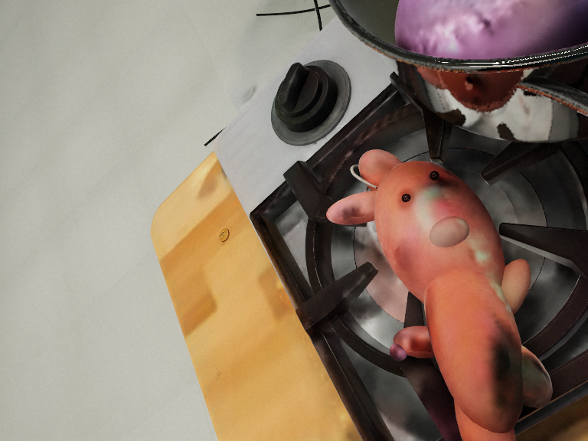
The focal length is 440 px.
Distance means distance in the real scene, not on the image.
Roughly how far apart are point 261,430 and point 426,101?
17.1 centimetres

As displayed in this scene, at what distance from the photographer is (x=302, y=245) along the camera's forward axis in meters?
0.22

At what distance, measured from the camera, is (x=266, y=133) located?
25.0cm

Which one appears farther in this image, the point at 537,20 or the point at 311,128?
the point at 311,128

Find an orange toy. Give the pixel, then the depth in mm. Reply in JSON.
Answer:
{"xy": [418, 233], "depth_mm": 142}

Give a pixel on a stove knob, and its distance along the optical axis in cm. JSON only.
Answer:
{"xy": [314, 85], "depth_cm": 22.1}

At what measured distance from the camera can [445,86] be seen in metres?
0.12

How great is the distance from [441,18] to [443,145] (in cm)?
5.8

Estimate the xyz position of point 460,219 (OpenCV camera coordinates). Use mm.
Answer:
(53, 0, 138)

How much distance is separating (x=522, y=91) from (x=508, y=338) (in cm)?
6.7

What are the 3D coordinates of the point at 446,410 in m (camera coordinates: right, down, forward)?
(0.050, 0.062, 0.142)

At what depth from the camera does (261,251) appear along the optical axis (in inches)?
9.81

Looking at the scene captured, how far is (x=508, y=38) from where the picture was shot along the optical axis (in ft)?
0.37

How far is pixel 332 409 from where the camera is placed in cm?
20.0

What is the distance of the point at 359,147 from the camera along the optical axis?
0.648ft

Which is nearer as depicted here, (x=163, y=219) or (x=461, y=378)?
(x=461, y=378)

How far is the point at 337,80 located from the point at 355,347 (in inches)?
5.36

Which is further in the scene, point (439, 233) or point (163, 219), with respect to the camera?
point (163, 219)

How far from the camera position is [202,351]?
9.96 inches
